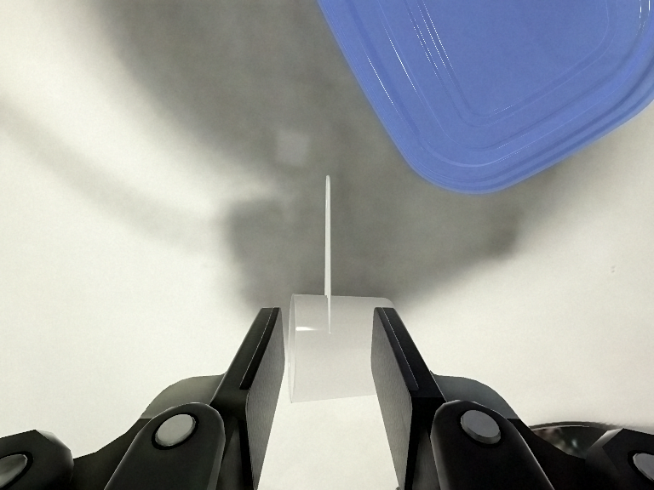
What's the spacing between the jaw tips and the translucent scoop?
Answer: 31 mm
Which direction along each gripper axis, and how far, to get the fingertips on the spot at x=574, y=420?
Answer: Right: 168 mm, then down: 113 mm, then forward: 76 mm
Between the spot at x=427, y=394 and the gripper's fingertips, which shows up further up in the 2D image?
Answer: The gripper's fingertips
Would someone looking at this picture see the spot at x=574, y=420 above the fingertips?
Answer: No
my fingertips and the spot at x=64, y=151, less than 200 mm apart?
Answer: Yes
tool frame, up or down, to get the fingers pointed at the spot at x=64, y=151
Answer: Up
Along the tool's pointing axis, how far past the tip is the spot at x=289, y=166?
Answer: 53 mm
